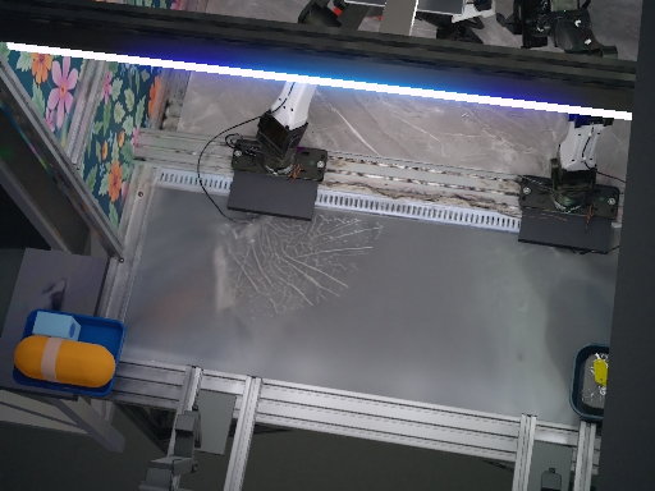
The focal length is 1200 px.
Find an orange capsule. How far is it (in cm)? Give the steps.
Position in the image: (86, 356)
Edge pixels: (14, 352), (114, 369)
Apparent span = √((114 - 14)² + (369 - 352)²) = 101 px
Physical span ≈ 20.0 cm
Depth = focal length × physical span / apparent span = 1200 × 20.0 / 101 = 237.6 cm
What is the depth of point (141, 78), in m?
2.610
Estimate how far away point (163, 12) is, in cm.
159.6
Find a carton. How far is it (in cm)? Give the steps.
Position in the image: (67, 324)
Edge pixels: (34, 323), (80, 329)
Apparent span = √((80 - 34)² + (329 - 323)²) = 46 px
Physical span ≈ 9.4 cm
Depth = focal length × physical span / apparent span = 1200 × 9.4 / 46 = 245.2 cm
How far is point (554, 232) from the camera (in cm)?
245.7
